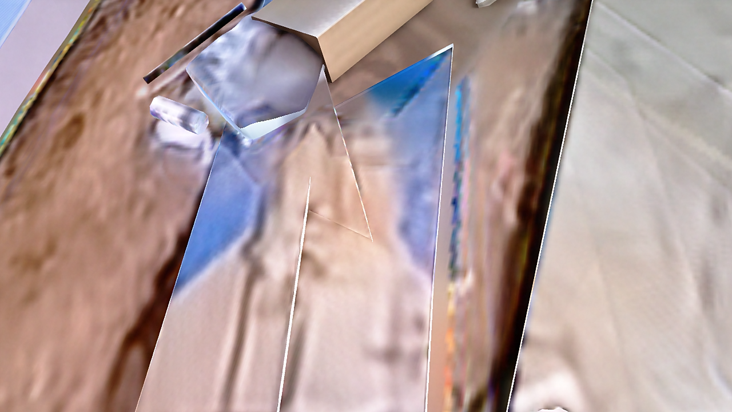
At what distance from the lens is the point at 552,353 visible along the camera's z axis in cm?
45.1

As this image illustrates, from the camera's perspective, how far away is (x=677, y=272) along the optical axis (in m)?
0.464

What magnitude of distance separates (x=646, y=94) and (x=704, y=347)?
0.173m

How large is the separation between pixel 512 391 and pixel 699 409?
85 mm

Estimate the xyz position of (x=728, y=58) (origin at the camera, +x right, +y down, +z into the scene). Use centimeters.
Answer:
(21.8, -8.9, 54.8)

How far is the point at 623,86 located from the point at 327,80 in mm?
221

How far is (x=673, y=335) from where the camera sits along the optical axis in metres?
0.443

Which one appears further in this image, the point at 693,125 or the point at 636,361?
the point at 693,125

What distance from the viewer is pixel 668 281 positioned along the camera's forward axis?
46.2cm

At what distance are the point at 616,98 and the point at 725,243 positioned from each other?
121mm

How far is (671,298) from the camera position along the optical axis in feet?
1.495

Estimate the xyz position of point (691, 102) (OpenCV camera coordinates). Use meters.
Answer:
(0.190, -0.061, 0.533)

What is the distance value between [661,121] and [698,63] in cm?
5.2

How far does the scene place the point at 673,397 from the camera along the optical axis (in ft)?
1.388

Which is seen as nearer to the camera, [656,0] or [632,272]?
[632,272]

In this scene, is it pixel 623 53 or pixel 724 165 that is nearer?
pixel 724 165

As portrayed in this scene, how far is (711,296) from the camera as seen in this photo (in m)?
0.452

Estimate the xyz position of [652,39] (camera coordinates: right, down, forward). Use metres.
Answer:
(0.180, -0.105, 0.572)

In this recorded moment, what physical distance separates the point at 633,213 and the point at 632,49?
13.0 centimetres

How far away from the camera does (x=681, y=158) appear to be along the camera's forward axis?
509mm

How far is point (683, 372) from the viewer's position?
0.430m

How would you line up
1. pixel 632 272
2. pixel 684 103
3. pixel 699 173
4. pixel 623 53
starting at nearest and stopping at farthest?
pixel 632 272 < pixel 699 173 < pixel 684 103 < pixel 623 53

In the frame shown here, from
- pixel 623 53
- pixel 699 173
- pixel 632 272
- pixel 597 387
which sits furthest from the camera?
pixel 623 53
